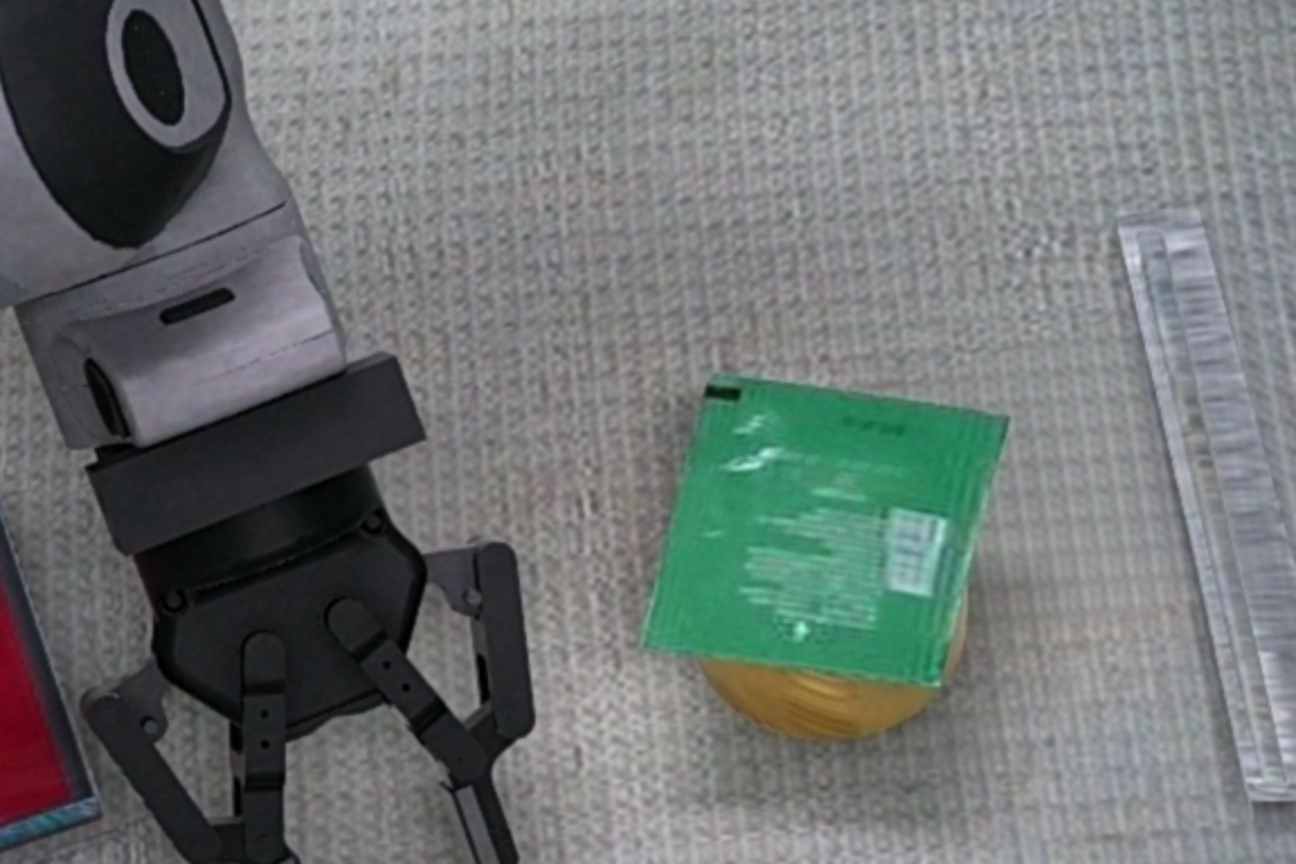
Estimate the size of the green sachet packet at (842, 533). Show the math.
Real size ≈ 9.1 cm
Opposite edges: (675, 509), (971, 552)
Size in pixels = sqrt((971 - 675)^2 + (552 - 509)^2) = 299 px
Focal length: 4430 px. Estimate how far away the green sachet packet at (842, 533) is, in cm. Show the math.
Distance from the camera = focal length * real size / size in pixels = 4430 * 9.1 / 299 = 134.8 cm
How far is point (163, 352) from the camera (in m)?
1.22
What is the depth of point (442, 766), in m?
1.32
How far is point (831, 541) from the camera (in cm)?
134.3
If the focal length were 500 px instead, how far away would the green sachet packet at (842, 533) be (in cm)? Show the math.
Distance from the camera = focal length * real size / size in pixels = 500 * 9.1 / 299 = 15.2 cm
